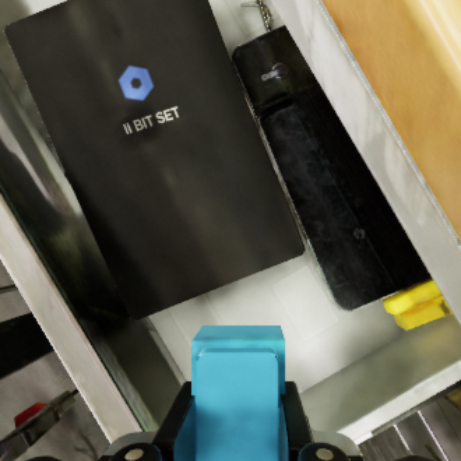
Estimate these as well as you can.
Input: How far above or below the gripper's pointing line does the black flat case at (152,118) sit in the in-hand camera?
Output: 142 mm up
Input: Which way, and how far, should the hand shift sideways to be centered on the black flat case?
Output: 60 mm left
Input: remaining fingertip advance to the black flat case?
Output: 76 mm
